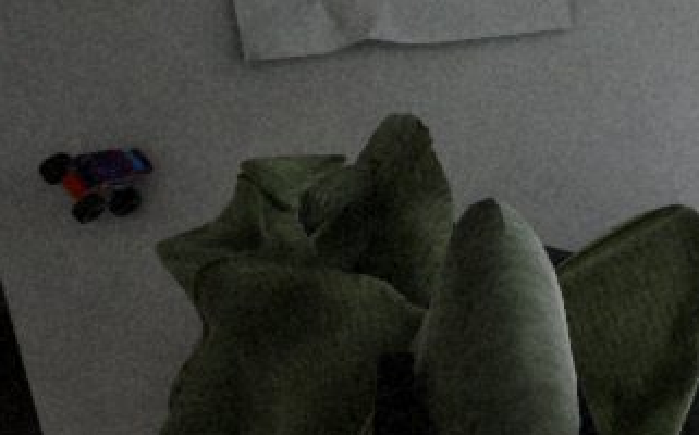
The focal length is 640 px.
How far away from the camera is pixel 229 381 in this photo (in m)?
0.24

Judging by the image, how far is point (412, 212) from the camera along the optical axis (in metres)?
0.22

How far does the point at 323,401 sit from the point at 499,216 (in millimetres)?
100

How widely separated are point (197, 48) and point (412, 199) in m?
0.41

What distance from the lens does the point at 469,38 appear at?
0.53m

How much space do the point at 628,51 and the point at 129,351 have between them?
1.617ft

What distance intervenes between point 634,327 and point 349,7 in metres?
0.44

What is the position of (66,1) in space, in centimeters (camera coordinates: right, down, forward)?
(-23.9, -18.3, 60.0)

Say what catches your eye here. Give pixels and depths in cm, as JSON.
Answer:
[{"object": "purple toy car", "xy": [57, 168], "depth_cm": 52.5}]

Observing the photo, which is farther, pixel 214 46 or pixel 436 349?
pixel 214 46

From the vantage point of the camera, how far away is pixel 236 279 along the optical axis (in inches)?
8.77

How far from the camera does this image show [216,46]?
576mm

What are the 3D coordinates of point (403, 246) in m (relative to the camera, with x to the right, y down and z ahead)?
(0.020, 0.011, 0.221)

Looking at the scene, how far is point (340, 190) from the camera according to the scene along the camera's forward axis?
234 mm

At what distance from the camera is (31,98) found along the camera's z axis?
601mm

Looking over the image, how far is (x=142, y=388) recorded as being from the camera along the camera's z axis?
572 mm
